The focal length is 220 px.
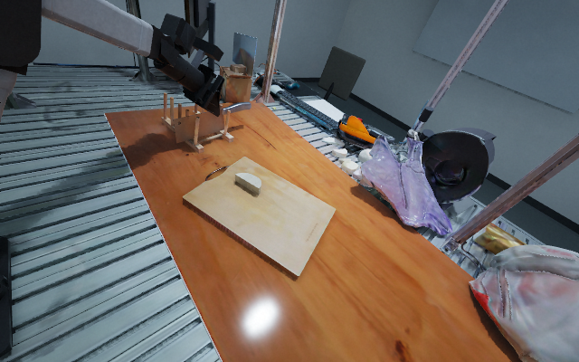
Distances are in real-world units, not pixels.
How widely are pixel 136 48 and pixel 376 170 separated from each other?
0.640 metres

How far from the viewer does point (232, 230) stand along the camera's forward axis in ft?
1.629

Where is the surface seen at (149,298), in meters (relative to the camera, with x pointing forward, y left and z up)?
(0.383, 0.242, -0.203)

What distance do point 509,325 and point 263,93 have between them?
3.597ft

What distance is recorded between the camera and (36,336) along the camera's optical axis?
1.038 ft

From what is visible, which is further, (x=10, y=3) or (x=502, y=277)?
(x=502, y=277)

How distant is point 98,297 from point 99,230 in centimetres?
13.9

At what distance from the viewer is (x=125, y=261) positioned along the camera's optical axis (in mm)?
415

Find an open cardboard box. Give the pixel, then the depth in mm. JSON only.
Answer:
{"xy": [242, 91], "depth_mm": 992}

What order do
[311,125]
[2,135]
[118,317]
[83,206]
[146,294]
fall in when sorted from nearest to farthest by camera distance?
[118,317] → [146,294] → [83,206] → [2,135] → [311,125]

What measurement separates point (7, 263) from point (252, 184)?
439 mm

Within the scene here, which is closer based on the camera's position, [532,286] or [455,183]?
[532,286]

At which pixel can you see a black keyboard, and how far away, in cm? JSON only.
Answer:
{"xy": [314, 112], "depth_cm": 108.7}

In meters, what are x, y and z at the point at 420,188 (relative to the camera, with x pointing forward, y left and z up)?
(0.659, -0.390, -0.023)

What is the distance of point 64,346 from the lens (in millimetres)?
316

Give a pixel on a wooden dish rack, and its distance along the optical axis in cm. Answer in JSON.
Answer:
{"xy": [225, 137], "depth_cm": 76.2}

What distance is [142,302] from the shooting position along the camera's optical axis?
1.232ft

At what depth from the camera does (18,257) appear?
0.380 m

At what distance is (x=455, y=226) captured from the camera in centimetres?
73.7

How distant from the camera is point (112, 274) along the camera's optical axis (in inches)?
15.55

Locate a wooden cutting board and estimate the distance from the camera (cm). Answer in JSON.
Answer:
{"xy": [296, 212], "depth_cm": 58.3}

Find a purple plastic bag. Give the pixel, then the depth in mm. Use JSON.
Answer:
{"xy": [387, 176], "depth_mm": 668}
